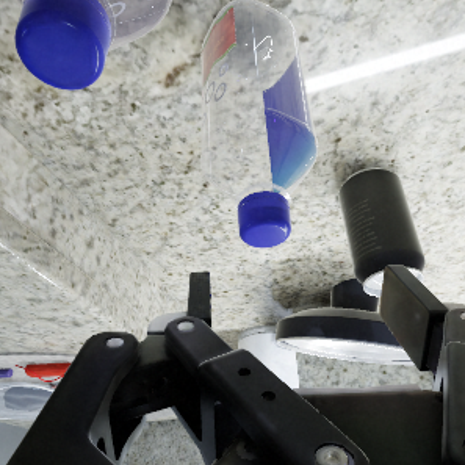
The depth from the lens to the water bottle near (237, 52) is 10.6 in.
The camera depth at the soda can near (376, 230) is 16.1 in.
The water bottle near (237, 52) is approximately 2.7 in in width.
